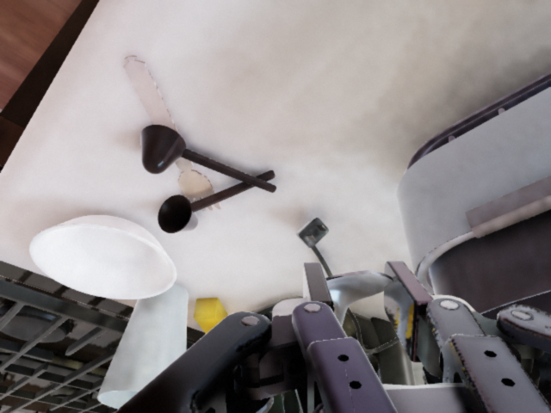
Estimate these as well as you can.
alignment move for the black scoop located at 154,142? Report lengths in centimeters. Left by 11.9 cm, then up by 4.2 cm
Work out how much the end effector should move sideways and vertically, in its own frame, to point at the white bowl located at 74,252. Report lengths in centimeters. Left by 24.0 cm, then down by 8.1 cm
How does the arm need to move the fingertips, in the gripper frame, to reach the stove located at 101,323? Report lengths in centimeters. Left by 24.9 cm, then down by 19.8 cm, then forward by 30.4 cm
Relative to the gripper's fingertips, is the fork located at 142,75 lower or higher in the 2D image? Higher
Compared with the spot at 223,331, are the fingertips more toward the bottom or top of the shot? Top
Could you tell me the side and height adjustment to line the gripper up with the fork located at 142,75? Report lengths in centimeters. Left by 11.9 cm, then up by 8.8 cm
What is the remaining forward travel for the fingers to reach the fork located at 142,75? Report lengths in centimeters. Around 13.1 cm
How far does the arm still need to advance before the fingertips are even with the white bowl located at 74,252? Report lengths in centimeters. Around 24.5 cm
